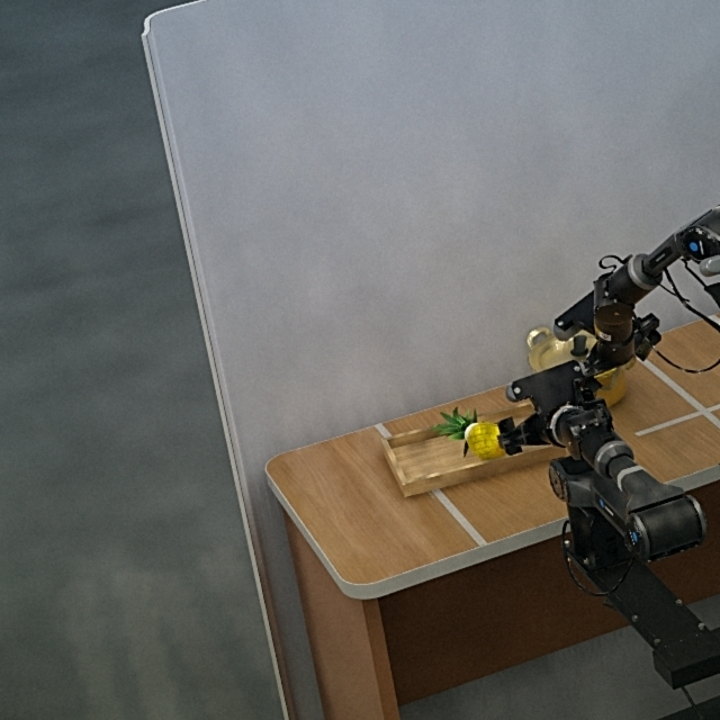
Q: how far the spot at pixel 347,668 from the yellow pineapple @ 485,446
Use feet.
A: 1.4
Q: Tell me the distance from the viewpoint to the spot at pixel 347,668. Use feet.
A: 14.4
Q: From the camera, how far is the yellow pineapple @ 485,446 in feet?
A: 14.1
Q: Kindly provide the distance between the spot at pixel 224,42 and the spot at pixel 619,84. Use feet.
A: 2.2
